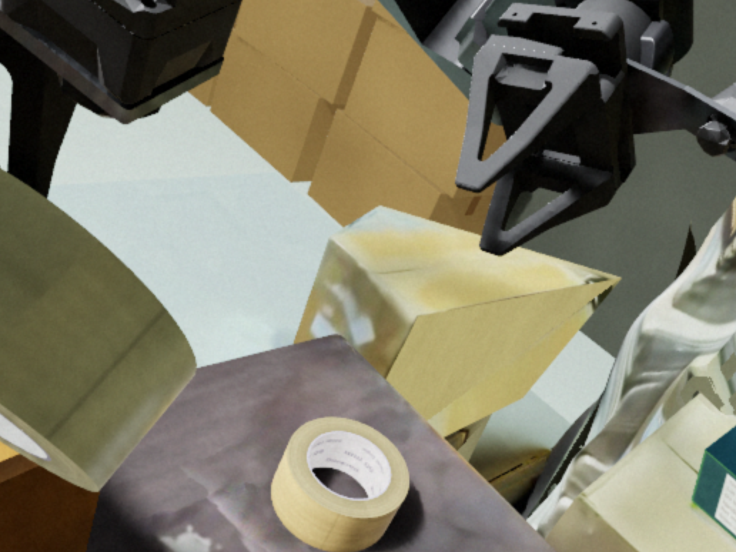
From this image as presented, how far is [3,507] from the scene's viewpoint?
0.957ft

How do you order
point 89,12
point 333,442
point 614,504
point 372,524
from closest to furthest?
point 89,12 → point 372,524 → point 333,442 → point 614,504

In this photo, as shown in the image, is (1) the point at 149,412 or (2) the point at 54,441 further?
(1) the point at 149,412

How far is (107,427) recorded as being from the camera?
0.20 meters

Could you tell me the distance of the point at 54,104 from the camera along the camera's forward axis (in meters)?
0.19

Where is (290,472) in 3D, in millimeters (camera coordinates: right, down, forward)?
(-63, 162, 564)

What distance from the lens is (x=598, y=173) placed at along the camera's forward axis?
14.64 inches

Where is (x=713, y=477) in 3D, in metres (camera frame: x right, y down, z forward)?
(0.362, 0.210, 0.677)

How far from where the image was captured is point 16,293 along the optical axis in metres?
0.18

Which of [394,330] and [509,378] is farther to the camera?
[509,378]

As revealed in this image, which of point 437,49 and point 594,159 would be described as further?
point 437,49

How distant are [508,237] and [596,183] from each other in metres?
0.06

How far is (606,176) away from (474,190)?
9.1 centimetres

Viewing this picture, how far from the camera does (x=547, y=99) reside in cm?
32.5

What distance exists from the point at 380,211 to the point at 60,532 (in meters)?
0.93

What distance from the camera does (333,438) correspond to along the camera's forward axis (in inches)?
24.55

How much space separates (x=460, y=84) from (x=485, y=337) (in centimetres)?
53.5

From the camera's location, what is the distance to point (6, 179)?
19.6 cm

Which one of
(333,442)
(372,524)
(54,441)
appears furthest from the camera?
(333,442)

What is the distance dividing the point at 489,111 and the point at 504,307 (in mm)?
791

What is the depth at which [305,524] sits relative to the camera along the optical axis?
56.0 centimetres

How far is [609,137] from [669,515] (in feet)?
1.64

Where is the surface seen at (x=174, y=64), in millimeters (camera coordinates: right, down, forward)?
(-30, -33, 116)
